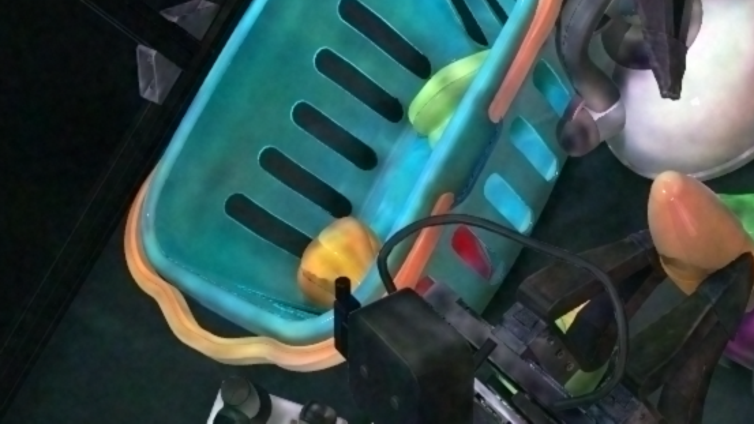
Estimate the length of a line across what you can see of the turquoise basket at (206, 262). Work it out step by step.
Real size ≈ 19.7 cm
Opposite edges: (225, 45), (533, 228)
Apparent size = √((533 − 225)² + (228 − 45)²) = 358 px
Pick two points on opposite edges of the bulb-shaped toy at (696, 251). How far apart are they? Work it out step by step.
Real size ≈ 3.8 cm
Opposite edges: (670, 278), (734, 214)
Apparent size = √((734 − 670)² + (278 − 214)²) = 91 px
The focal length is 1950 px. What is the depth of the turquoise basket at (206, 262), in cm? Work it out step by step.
Distance from the camera = focal length × real size ÷ apparent size = 1950 × 19.7 ÷ 358 = 107.3 cm
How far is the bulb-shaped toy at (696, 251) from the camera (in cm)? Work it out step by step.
Distance from the camera = focal length × real size ÷ apparent size = 1950 × 3.8 ÷ 91 = 81.4 cm
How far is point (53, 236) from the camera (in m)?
1.24
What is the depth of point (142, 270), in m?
1.02
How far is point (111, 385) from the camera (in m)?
1.18
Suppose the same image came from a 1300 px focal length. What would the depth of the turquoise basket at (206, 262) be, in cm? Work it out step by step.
Distance from the camera = focal length × real size ÷ apparent size = 1300 × 19.7 ÷ 358 = 71.5 cm
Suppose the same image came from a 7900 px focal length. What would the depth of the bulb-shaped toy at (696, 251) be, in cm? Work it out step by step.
Distance from the camera = focal length × real size ÷ apparent size = 7900 × 3.8 ÷ 91 = 329.9 cm
